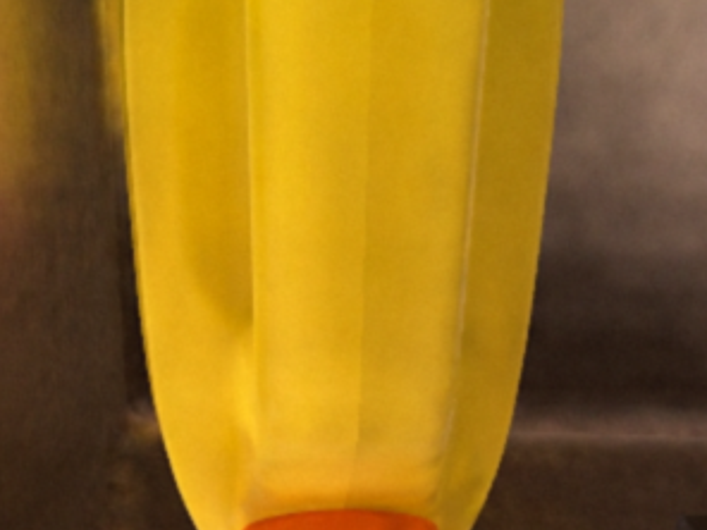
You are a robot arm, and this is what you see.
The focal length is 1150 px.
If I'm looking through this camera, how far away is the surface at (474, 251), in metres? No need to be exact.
About 0.17 m.

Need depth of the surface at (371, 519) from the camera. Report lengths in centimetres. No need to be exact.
About 17 cm.

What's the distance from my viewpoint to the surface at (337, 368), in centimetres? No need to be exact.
About 13 cm.

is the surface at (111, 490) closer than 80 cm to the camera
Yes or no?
Yes.

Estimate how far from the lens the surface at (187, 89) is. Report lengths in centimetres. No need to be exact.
About 16 cm.

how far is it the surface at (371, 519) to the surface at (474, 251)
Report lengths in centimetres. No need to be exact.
About 4 cm.

